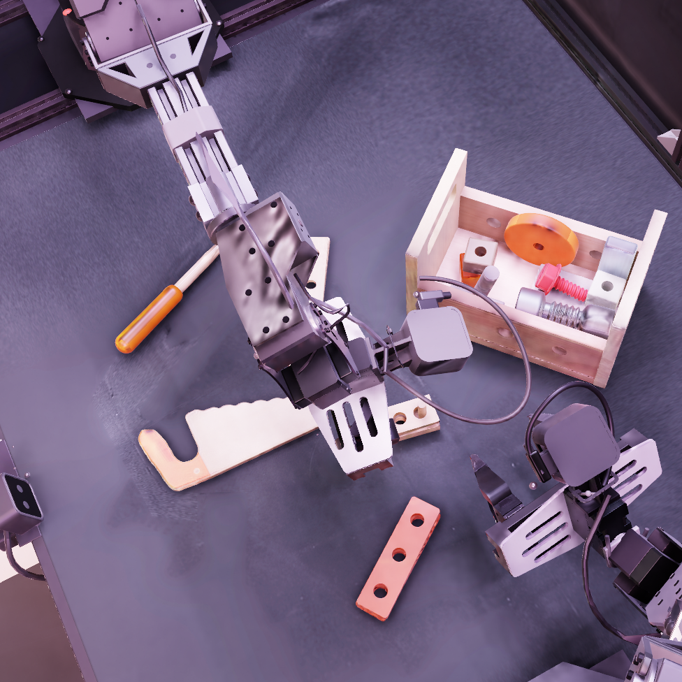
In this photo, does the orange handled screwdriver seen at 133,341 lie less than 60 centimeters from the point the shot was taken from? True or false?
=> false
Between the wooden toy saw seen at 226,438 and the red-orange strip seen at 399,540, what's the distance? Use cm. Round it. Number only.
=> 19
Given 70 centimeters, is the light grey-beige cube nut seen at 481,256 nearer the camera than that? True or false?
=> false
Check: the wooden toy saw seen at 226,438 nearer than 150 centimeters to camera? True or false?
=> true
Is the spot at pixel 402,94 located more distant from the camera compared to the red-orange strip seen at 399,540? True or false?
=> true
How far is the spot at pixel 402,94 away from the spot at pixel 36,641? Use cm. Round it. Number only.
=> 109
